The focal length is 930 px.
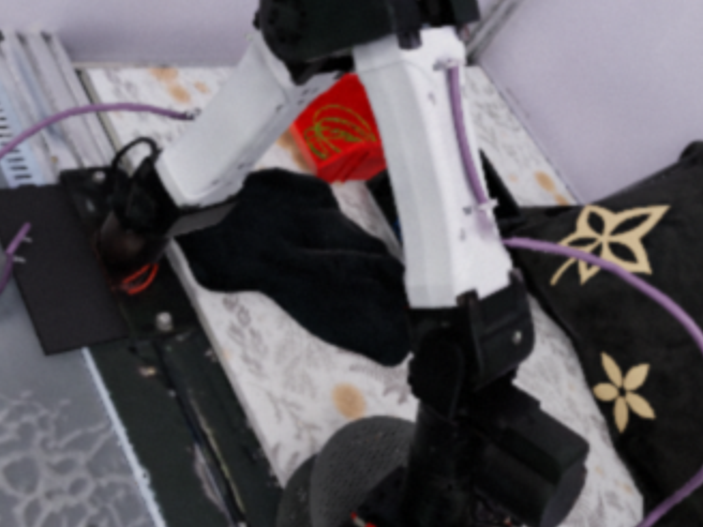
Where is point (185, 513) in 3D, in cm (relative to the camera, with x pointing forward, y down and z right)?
(80.1, 21.1, -14.1)

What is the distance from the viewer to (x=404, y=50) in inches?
22.94

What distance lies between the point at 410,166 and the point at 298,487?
38.7 cm

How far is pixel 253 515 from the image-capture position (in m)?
0.84

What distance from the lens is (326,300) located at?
101.2cm

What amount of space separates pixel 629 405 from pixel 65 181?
692mm

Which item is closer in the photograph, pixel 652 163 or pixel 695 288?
pixel 695 288

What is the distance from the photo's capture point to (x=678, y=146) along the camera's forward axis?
1327 mm

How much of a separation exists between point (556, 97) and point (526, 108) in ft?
0.20

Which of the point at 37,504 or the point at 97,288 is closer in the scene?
the point at 37,504

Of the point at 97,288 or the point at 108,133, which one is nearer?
the point at 97,288

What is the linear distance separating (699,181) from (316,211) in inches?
19.28

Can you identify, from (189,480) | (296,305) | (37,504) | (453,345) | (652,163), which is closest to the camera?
(453,345)

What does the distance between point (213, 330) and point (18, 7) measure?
0.42 m

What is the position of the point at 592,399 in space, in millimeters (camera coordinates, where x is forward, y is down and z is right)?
(1169, 167, 297)

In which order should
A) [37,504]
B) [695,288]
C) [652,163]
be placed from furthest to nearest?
[652,163] → [695,288] → [37,504]

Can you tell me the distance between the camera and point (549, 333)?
1203 millimetres

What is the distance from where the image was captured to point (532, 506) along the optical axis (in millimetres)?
618

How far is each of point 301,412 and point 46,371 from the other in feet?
0.82

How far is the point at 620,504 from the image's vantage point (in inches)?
42.71

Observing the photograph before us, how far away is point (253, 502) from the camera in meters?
0.84

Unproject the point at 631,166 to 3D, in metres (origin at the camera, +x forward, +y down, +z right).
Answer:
(1.386, -0.145, 0.415)

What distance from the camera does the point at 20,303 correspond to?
32.89 inches
